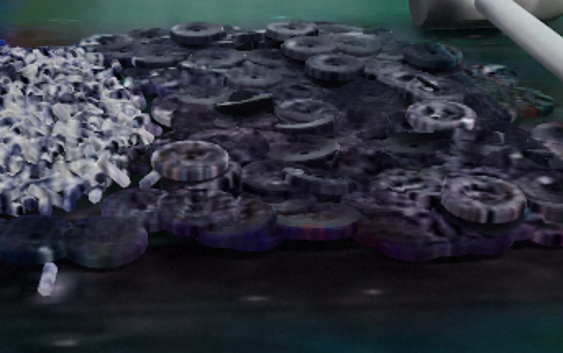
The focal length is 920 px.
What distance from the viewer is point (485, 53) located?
353 mm

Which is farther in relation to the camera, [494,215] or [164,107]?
[164,107]

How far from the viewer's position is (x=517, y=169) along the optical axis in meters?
0.246

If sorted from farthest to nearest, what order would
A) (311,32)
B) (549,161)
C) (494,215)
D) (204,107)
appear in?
(311,32)
(204,107)
(549,161)
(494,215)

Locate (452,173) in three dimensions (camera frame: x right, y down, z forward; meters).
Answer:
(0.044, -0.001, 0.240)

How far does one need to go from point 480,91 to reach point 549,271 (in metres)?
0.101

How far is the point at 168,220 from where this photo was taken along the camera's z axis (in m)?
0.213

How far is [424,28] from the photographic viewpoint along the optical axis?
373 millimetres

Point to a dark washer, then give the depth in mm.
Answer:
(342, 61), 311 mm

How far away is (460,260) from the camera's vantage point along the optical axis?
212mm

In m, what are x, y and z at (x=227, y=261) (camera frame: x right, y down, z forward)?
(-0.012, 0.020, 0.208)

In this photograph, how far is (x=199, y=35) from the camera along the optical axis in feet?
1.091

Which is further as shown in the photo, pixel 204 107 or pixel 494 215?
pixel 204 107

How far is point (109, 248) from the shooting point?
0.671 ft

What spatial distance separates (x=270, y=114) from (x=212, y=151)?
42 mm

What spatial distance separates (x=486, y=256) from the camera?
21.4cm

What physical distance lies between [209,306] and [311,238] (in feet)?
0.105

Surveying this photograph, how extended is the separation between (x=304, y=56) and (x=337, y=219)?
11.4 cm
